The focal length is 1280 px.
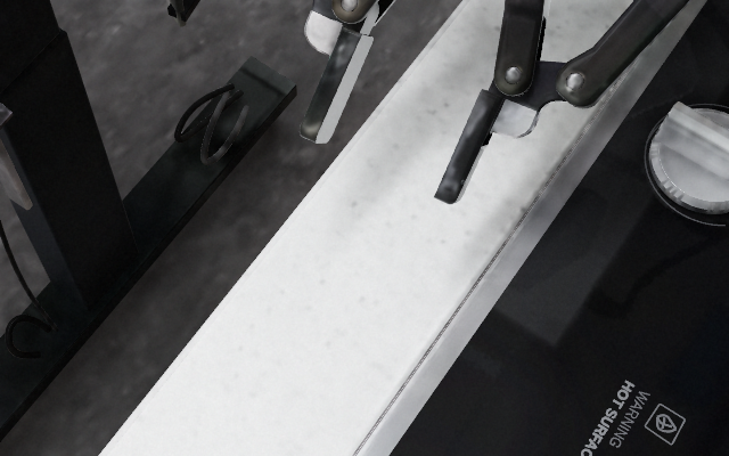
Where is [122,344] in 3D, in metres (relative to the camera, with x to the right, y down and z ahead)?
(-0.257, 0.124, 1.362)

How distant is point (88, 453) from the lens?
1.31 metres

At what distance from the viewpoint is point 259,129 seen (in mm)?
1386

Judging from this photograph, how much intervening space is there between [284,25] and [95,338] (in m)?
0.45

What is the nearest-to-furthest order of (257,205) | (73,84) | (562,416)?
(562,416) < (73,84) < (257,205)

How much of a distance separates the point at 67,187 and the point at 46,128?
98mm

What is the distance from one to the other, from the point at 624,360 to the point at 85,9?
123.2cm

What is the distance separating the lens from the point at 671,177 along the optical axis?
0.45 m

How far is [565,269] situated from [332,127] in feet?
0.32

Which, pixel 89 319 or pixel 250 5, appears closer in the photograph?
pixel 89 319

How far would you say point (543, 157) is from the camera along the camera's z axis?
1.537 ft

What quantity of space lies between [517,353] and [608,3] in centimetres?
15.3

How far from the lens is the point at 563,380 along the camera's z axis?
427 millimetres

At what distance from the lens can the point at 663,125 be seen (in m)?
0.45

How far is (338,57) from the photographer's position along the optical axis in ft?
1.32

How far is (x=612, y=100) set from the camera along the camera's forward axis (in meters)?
0.47

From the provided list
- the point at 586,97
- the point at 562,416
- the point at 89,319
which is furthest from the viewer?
the point at 89,319

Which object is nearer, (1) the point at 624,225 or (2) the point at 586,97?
(2) the point at 586,97

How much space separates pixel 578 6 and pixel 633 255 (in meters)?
0.11

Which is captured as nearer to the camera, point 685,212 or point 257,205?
point 685,212

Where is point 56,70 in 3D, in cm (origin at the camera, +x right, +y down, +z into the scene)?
(-23.3, -11.9, 96.9)

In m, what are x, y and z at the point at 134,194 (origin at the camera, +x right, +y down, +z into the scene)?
(-0.241, -0.035, 1.345)

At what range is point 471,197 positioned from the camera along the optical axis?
461mm
